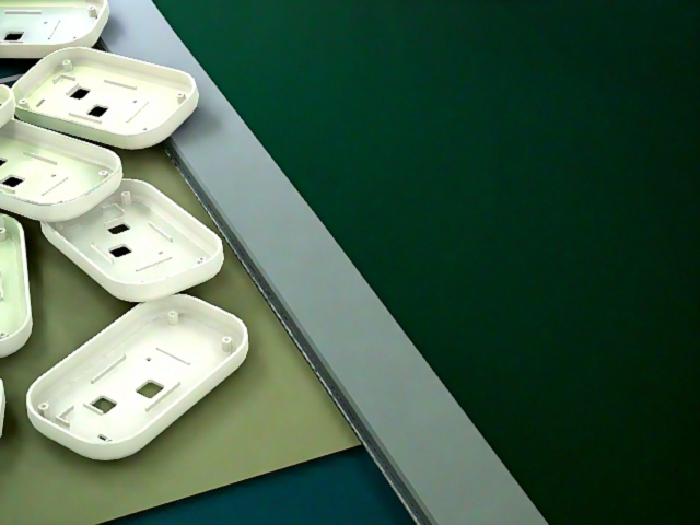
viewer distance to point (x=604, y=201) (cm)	88.7
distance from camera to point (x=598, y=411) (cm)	76.5
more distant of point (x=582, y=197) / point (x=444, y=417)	point (x=582, y=197)
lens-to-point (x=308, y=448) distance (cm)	74.3
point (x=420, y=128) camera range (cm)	93.9
